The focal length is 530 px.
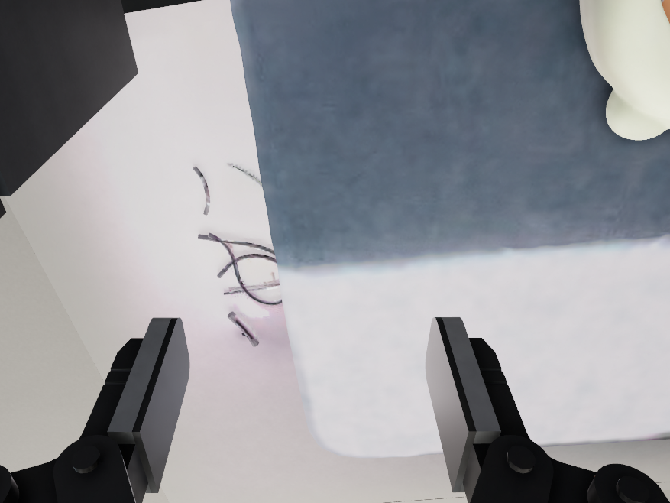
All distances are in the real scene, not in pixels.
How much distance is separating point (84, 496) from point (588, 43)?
374mm

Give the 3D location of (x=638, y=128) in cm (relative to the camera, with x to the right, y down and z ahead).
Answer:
(21.2, -8.6, 37.8)

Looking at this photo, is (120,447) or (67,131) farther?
(67,131)

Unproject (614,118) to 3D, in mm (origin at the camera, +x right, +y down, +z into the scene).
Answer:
(196, -94, 380)

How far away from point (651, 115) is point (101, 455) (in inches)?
15.62

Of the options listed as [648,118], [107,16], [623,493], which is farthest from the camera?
[107,16]

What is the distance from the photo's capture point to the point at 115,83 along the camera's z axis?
648 mm

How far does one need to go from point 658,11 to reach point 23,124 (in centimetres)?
47.6

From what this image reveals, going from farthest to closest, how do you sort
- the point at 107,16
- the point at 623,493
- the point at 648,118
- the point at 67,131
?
the point at 107,16, the point at 67,131, the point at 648,118, the point at 623,493

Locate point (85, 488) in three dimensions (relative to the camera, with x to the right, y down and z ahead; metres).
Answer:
(-0.045, 0.043, 0.094)

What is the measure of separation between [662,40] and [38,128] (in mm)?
487

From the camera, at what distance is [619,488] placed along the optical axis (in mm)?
96

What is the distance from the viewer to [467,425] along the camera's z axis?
0.109 metres

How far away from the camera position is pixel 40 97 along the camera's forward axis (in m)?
0.478

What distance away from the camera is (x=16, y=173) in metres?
0.436

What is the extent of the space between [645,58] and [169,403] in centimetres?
34.2

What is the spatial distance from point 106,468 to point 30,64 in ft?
1.573

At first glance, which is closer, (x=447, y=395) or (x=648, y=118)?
(x=447, y=395)

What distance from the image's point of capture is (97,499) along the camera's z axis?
3.65 inches

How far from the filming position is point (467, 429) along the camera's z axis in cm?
10.9

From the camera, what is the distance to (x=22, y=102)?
0.449 meters

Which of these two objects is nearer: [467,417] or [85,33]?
[467,417]

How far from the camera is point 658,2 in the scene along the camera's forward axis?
1.010ft
